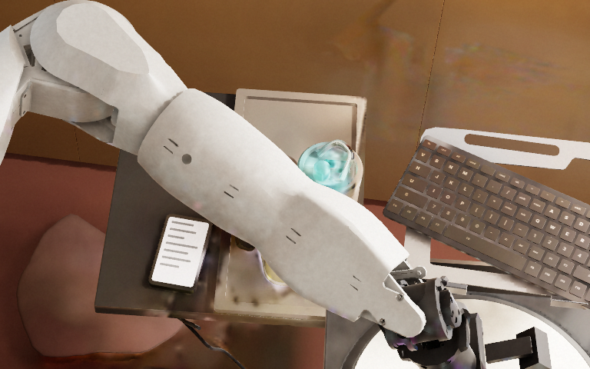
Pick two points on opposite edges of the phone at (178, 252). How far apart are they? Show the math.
True size ≈ 7.5 cm
Edges: (157, 247), (204, 259)
Apparent size = √((204 - 157)² + (259 - 247)²) = 49 px
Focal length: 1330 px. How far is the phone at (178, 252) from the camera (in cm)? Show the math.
Depth = focal length · true size / apparent size = 1330 · 7.5 / 49 = 203.6 cm
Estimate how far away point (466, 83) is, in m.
2.462
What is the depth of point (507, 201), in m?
1.577
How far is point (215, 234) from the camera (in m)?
2.069
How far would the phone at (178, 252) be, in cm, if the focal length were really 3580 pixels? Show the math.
Depth = focal length · true size / apparent size = 3580 · 7.5 / 49 = 548.0 cm
